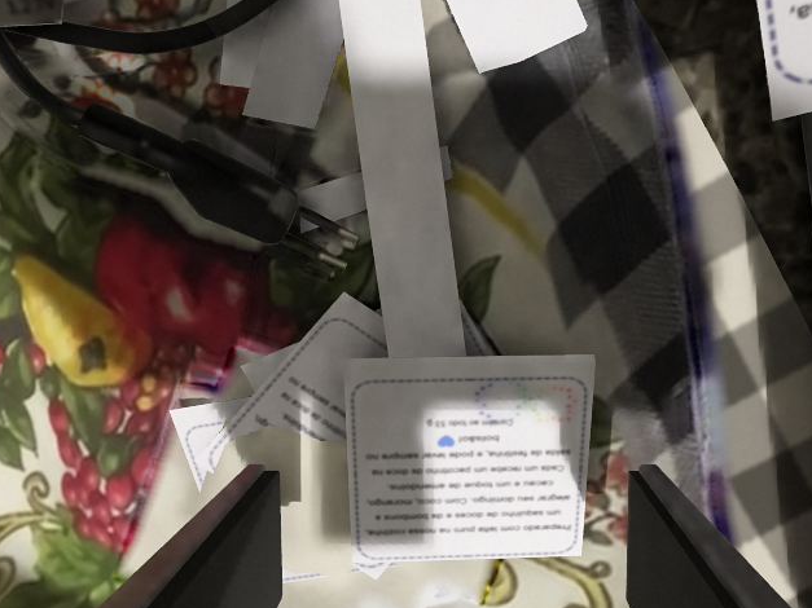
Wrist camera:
### How far ahead of the fingertips is the printed card near (499, 481), measured along the gripper's pointing direction, in centimetres? Reply in plain English.
The remaining forward travel before the fingers are even with the printed card near (499, 481) is 2.1 cm.

### how about the thin white paper strip near (407, 230), up or down from the gripper axis in the gripper cam? Reply in plain English.
Per the wrist feed, pointing the jaws at the thin white paper strip near (407, 230) needs a move up.

### Is the printed card near (499, 481) on the left or right of the gripper as seen in the photo? Reply in plain English.
With respect to the fingers, the printed card near (499, 481) is located on the right.

### how much sideways and how much vertical for the gripper to target point (505, 261)
(in centimetres) Reply in plain English.
The in-plane displacement between the gripper axis and point (505, 261) amounts to 1.3 cm right and 5.6 cm up.

